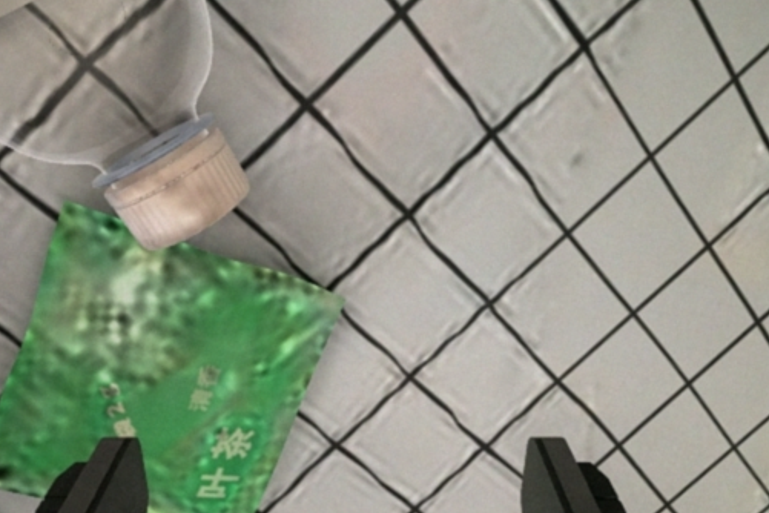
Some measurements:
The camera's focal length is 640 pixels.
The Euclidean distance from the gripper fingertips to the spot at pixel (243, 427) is 7.3 centimetres.
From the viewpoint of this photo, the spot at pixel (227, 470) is 21.7 centimetres away.
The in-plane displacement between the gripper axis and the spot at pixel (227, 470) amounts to 3.9 centimetres to the left and 5.0 centimetres down.
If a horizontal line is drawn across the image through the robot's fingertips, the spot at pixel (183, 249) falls above it.
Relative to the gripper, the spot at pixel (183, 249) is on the left.
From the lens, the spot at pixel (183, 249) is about 19.0 centimetres away.
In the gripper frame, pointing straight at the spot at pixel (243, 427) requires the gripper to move down.
